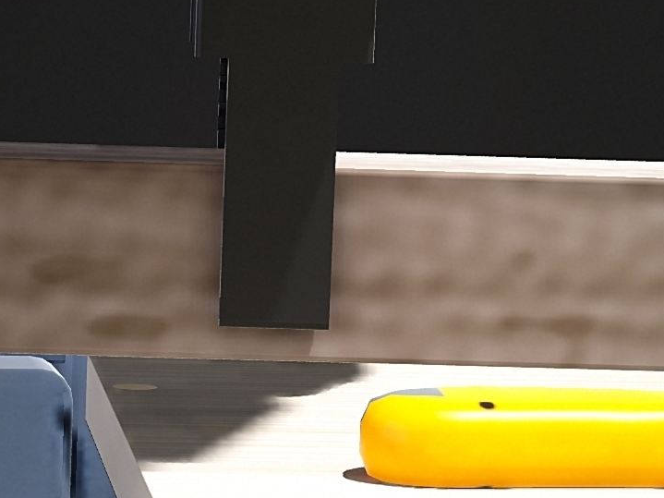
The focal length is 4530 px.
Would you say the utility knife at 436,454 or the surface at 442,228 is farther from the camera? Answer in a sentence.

The utility knife at 436,454 is the more distant one.

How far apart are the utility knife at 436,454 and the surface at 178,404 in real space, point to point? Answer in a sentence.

I get 12.2 centimetres.

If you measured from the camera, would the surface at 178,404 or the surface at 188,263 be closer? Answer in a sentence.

I'd say the surface at 188,263.

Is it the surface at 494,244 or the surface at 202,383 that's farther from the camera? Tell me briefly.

The surface at 202,383, by depth.

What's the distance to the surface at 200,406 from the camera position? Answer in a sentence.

The camera is 96.3 centimetres from the surface at 200,406.

